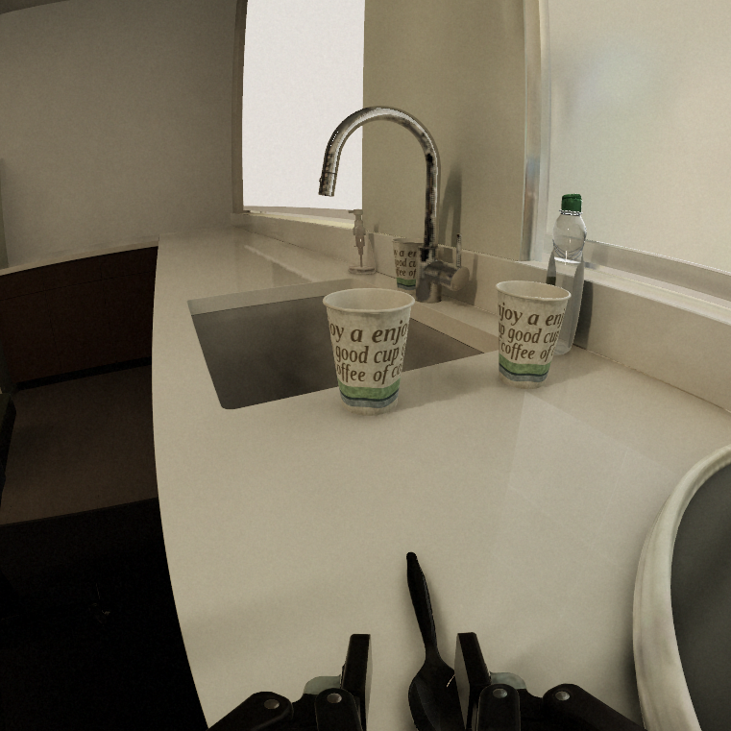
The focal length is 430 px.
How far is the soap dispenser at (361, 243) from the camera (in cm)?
114.9
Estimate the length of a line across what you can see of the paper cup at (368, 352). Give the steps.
True size ≈ 13.4 cm
Edge pixels: (368, 288), (368, 415)
Size in pixels = 415 − 288 = 127 px
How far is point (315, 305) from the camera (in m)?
0.962
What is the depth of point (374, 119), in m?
0.672
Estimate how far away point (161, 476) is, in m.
0.313
